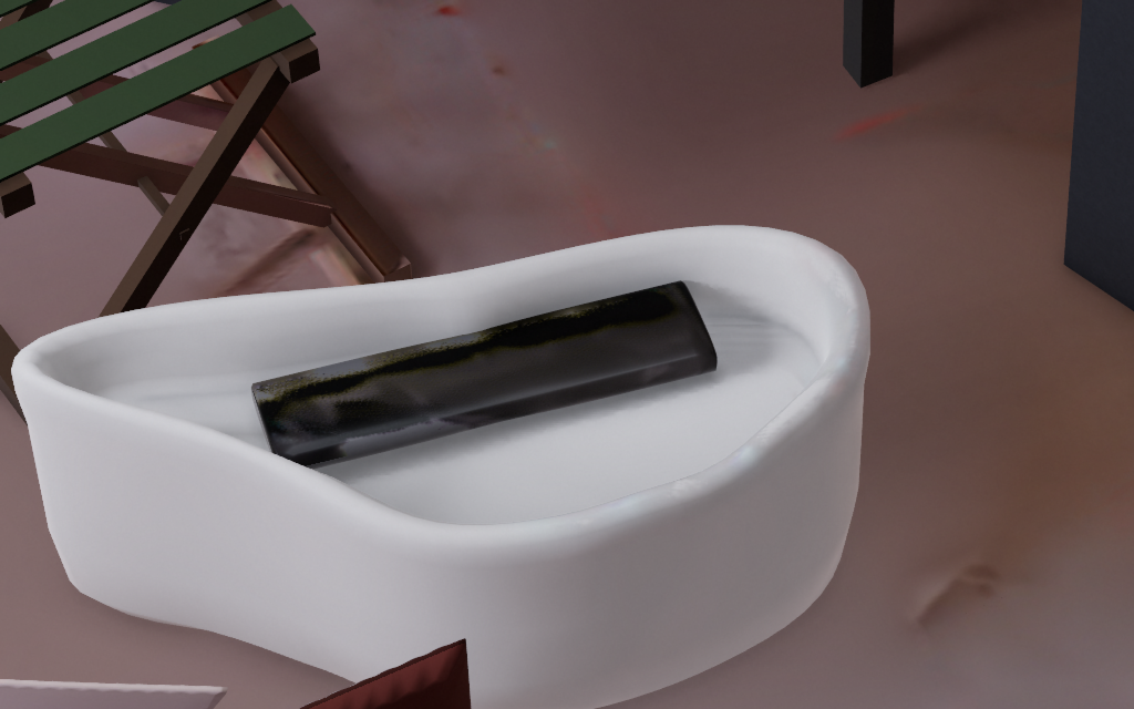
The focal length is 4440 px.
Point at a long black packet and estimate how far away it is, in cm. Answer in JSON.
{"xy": [338, 393], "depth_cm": 316.9}
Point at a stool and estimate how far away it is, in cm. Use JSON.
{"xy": [51, 80], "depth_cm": 326.6}
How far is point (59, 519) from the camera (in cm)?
324.1
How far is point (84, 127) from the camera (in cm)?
323.3
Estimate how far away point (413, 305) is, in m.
3.193
